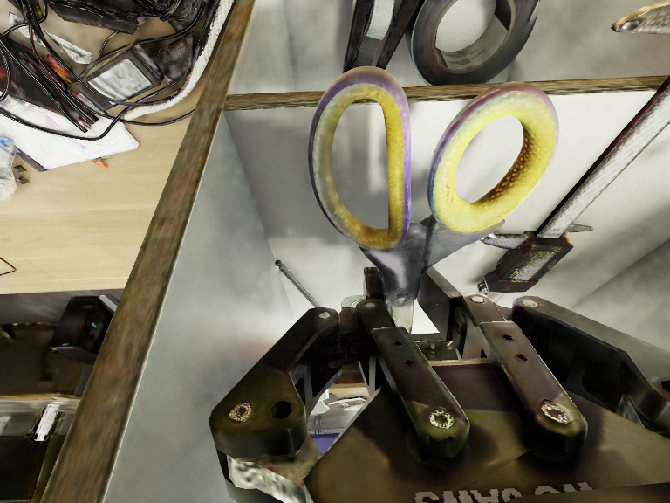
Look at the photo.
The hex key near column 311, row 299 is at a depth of 0.28 meters.
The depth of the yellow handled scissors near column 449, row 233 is 0.13 meters.
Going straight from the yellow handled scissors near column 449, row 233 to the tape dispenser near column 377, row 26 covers 0.28 meters.
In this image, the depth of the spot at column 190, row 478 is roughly 0.09 meters.
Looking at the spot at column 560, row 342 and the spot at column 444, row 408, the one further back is the spot at column 560, row 342.
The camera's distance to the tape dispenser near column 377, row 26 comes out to 0.31 meters.
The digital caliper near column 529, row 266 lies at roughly 0.23 meters from the camera.
